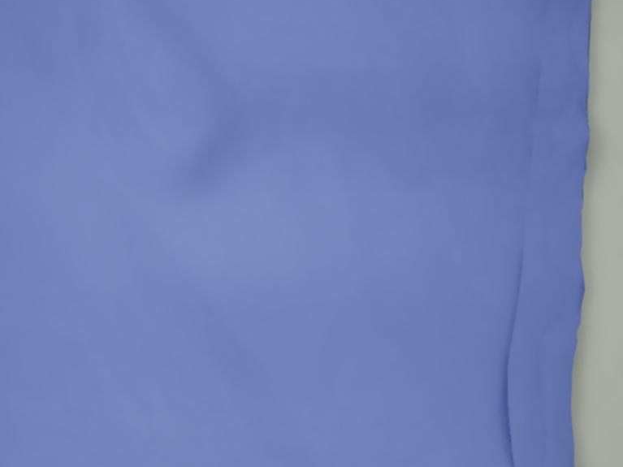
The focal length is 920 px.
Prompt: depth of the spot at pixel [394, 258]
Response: From where the picture was taken, the spot at pixel [394, 258] is about 34.9 centimeters away.

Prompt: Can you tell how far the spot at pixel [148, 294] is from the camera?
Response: The camera depth at the spot at pixel [148, 294] is 33.8 centimeters.

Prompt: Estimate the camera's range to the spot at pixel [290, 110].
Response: The spot at pixel [290, 110] lies at roughly 37.9 centimeters from the camera.

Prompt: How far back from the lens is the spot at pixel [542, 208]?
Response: The distance between the lens and the spot at pixel [542, 208] is 35.8 centimeters.

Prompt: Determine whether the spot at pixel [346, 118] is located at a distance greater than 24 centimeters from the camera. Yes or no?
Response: yes

